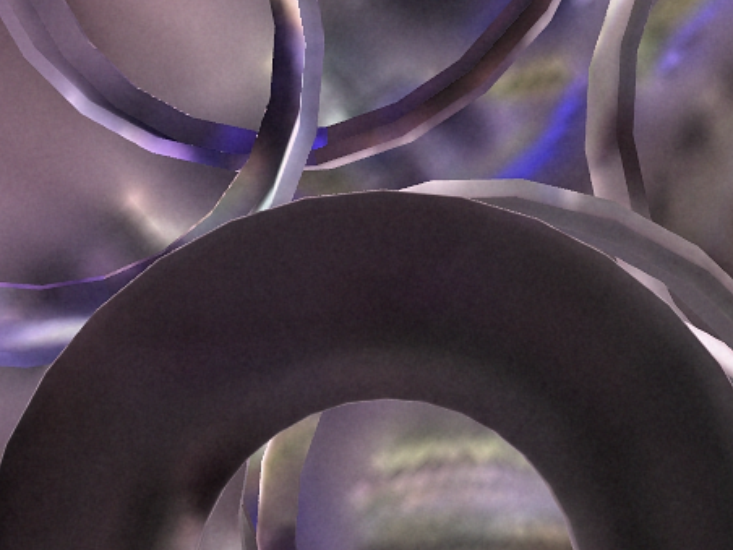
Judging by eye, the dark washer located at x=150, y=359 is 6.8 cm from the camera.
The dark washer located at x=150, y=359 and the spot at pixel x=628, y=403 sit about 3.4 cm from each other.
The spot at pixel x=294, y=47 lies at roughly 9.3 cm from the camera.
The estimated depth of the spot at pixel x=159, y=464 from the camera is 6.7 cm.
From the lens, the spot at pixel x=106, y=357 is about 6.7 cm away.
Seen from the camera, the spot at pixel x=628, y=403 lies at a depth of 6.8 cm.
Judging by eye, the spot at pixel x=184, y=351 is 6.8 cm from the camera.
The vector from the spot at pixel x=482, y=315 to the spot at pixel x=294, y=47 has a length of 3.9 cm.
